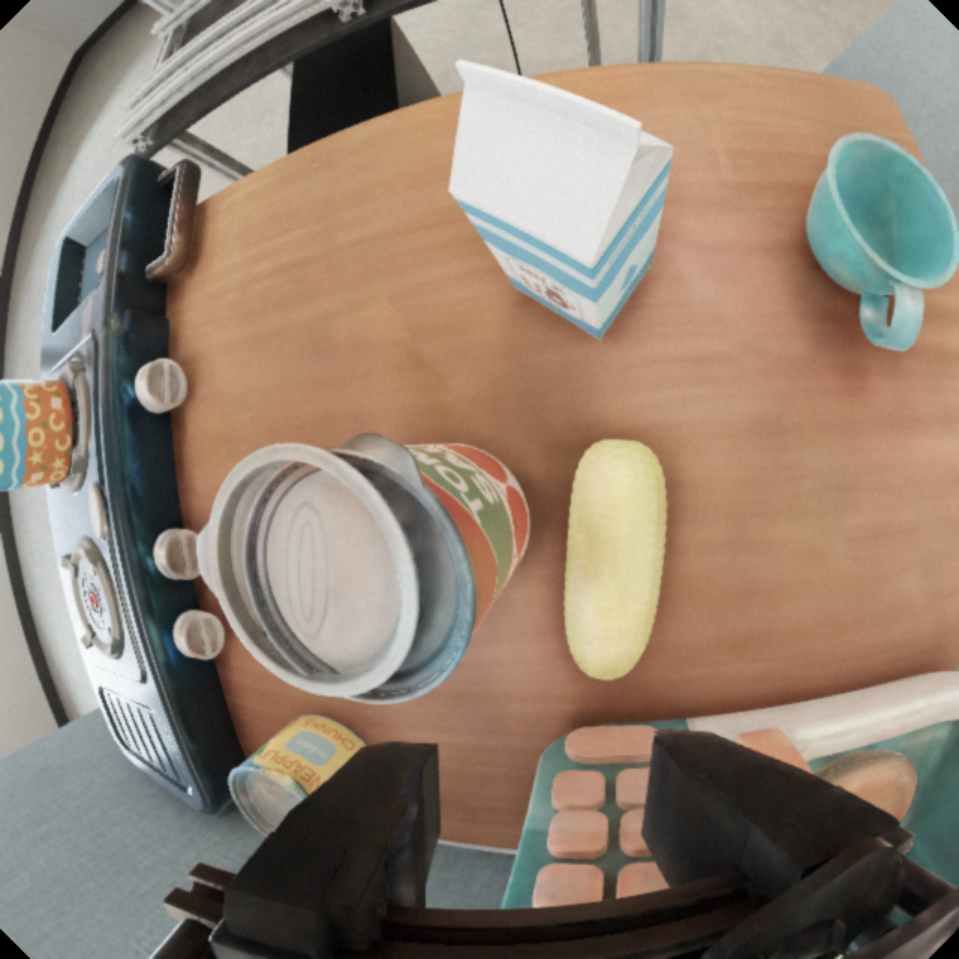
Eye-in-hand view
If the gripper were to line up with the teal cup at (889, 203), would it shift left or right?
right

How far forward is the spot at pixel (580, 791), measured from the fingertips along where the gripper points? Report lengths in millimeters. Just the number.
56

Give the horizontal offset in the image from the fingertips to the pale yellow corn at (613, 595). Report lengths in millimeters. Just the number. Count right as positive.
+30

Find the left/right offset of the spot at pixel (580, 791) relative to the tips of the gripper. Report lengths in millimeters. Just the number. Positive means right.
+21

